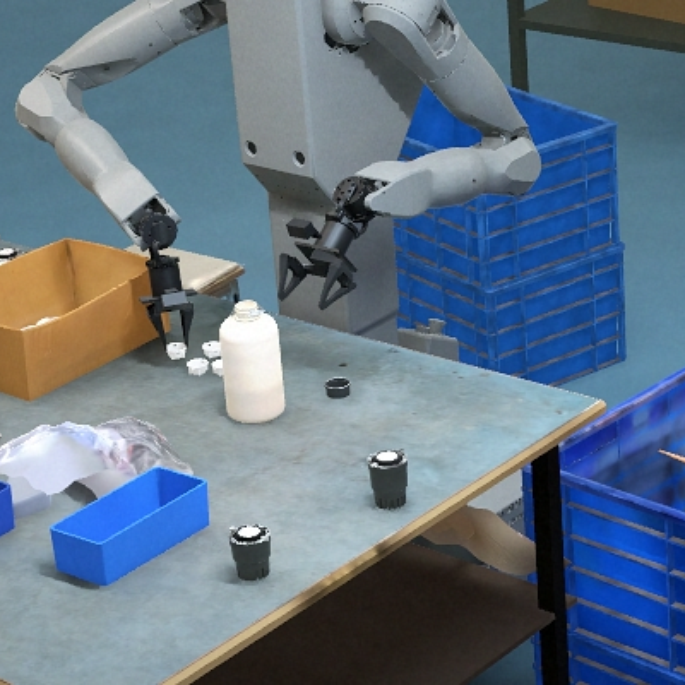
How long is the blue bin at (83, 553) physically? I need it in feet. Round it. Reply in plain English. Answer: The estimate for the length of the blue bin at (83, 553) is 1 ft.
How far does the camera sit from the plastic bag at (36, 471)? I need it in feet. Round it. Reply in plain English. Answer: The plastic bag at (36, 471) appears at a camera distance of 13 ft.
